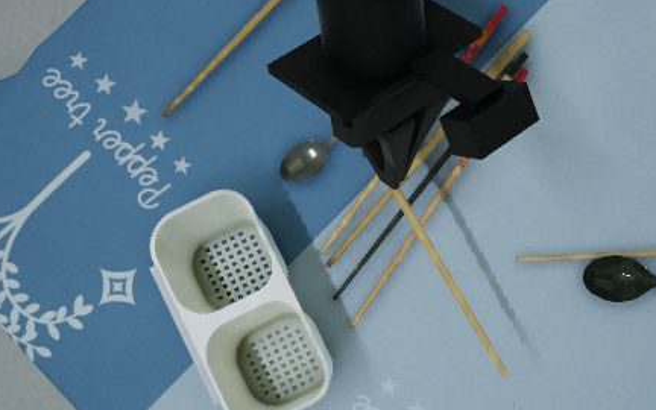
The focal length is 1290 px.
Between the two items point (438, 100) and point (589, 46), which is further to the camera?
point (589, 46)

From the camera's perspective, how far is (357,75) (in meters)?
0.695

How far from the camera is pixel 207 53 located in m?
0.989

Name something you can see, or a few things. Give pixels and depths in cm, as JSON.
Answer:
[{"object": "silver spoon", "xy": [302, 167], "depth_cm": 97.2}, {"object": "white double utensil holder", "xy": [211, 322], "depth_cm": 84.5}, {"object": "black spoon", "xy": [599, 272], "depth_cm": 95.0}, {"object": "plain wooden chopstick", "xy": [378, 207], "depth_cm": 96.2}]

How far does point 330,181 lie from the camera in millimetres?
973

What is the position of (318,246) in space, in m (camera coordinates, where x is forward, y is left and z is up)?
(0.968, 0.007, -0.031)

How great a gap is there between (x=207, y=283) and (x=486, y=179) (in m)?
0.223

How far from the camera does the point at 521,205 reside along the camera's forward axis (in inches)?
37.93

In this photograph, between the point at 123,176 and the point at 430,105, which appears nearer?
the point at 430,105

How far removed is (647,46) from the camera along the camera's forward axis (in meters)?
0.972

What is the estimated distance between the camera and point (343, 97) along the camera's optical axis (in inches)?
26.98

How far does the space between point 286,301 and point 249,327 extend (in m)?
0.105

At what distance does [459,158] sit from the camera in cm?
97.0

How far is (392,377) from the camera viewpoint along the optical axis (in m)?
0.953

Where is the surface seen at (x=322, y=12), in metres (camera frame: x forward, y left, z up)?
(0.682, 0.003, 0.101)

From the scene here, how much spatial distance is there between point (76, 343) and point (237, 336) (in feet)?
0.409

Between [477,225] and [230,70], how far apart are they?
0.222m
